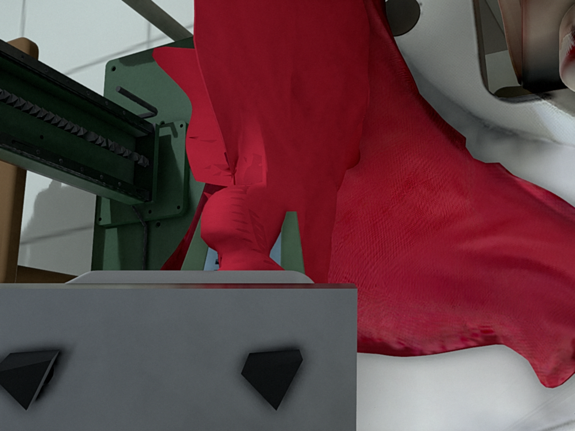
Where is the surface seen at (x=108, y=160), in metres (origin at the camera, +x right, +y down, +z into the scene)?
(-0.288, -0.088, 0.994)

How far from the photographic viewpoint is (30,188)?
1.610m

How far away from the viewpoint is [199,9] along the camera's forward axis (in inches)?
5.36

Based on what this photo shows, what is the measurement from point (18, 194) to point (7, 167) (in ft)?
0.152

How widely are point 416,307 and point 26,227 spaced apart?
4.860ft

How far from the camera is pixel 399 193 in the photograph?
31.6cm

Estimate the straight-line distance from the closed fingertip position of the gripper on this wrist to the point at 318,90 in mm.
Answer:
107

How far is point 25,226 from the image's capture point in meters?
1.586

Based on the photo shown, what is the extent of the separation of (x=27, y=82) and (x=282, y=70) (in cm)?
77.0

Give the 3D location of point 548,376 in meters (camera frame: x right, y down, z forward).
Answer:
(0.112, 0.069, 0.264)

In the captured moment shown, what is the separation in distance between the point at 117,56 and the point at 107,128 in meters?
0.649

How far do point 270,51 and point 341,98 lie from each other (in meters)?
0.091

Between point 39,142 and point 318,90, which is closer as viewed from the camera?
point 318,90

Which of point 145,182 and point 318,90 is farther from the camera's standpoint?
point 145,182

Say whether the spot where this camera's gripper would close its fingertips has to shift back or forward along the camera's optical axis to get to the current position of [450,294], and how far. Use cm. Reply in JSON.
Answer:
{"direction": "forward", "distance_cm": 14.0}

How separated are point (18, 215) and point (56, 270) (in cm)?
58.2

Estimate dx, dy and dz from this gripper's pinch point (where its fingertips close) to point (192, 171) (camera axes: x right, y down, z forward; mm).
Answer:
(-46, -35, 207)

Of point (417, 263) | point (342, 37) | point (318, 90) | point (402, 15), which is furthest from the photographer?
point (402, 15)

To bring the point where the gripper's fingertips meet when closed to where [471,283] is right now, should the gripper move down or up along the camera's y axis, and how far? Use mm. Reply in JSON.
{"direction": "down", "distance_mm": 21}

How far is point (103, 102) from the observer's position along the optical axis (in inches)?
37.27

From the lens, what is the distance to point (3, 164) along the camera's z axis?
973 millimetres

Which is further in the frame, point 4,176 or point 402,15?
point 4,176

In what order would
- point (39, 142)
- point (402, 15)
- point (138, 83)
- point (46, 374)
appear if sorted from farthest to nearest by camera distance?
1. point (138, 83)
2. point (39, 142)
3. point (402, 15)
4. point (46, 374)

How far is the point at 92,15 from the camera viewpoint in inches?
65.06

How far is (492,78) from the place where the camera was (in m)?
1.126

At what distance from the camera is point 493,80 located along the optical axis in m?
1.124

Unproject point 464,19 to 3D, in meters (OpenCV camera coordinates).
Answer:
(0.099, -0.110, 0.346)
